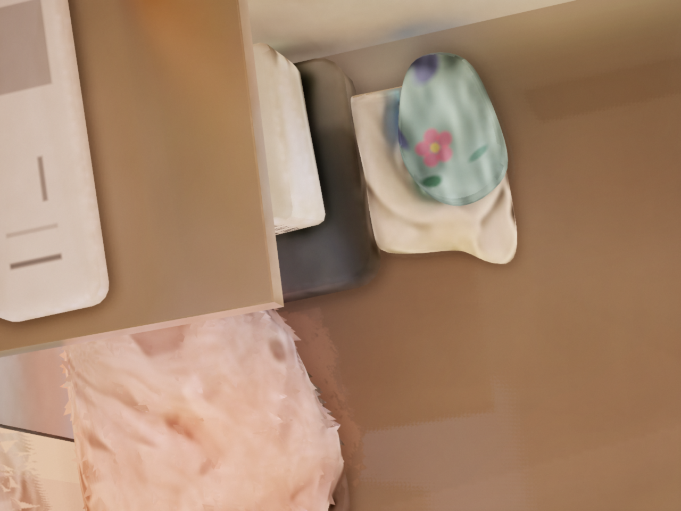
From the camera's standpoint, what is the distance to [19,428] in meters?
1.043

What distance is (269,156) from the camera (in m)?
1.047

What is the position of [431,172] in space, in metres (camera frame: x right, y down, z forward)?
(0.053, -0.048, 1.109)

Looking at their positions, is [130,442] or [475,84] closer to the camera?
[130,442]

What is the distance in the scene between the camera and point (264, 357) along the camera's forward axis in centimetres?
106.2

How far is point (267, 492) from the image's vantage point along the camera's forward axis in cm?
104.8

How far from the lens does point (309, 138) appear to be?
111.8 cm

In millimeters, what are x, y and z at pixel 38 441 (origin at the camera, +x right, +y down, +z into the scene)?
(-168, 103, 1066)

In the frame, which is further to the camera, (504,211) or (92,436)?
(504,211)

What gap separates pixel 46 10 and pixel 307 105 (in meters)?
0.295

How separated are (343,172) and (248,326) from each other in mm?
120

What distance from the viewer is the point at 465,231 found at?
44.19 inches

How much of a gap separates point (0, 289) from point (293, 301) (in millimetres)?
328

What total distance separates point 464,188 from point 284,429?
0.179 metres

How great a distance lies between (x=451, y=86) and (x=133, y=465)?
0.285m

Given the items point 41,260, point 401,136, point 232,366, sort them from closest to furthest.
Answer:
point 41,260, point 232,366, point 401,136

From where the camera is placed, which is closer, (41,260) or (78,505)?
(41,260)

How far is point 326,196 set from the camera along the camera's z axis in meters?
1.118

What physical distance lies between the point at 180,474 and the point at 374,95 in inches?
9.98

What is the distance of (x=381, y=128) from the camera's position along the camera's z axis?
3.692 ft

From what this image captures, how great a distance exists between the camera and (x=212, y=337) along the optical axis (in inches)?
40.63

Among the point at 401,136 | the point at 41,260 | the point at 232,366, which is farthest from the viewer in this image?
the point at 401,136

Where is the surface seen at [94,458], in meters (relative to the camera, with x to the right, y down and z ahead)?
(-0.135, 0.111, 1.055)
